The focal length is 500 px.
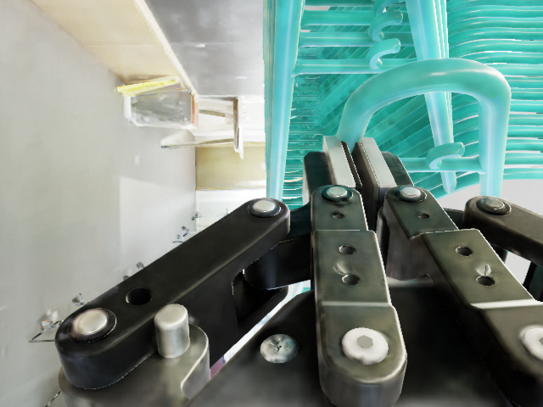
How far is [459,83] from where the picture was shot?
12.4 cm

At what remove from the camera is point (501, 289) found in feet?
0.276

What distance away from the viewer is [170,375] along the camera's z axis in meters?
0.085

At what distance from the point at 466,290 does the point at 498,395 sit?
0.057 feet

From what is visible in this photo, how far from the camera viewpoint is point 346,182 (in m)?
0.132

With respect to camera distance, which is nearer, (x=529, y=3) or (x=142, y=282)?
(x=142, y=282)

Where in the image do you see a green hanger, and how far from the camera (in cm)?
[392,79], 12.7 cm

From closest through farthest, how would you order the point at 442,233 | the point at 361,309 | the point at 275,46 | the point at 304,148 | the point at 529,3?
the point at 361,309 < the point at 442,233 < the point at 275,46 < the point at 529,3 < the point at 304,148

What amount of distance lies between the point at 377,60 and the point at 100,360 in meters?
0.147

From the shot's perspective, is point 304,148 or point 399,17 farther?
point 304,148

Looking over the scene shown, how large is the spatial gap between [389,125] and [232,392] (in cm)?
35.7

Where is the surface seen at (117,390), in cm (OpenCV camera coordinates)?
(-2.5, 3.1, 8.3)

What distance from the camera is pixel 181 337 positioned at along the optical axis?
8.7 centimetres

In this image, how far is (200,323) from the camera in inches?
3.90

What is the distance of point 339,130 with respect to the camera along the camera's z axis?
0.153 m

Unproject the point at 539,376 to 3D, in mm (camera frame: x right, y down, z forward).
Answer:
(35, 23, 66)

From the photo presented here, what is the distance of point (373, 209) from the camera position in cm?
13.3
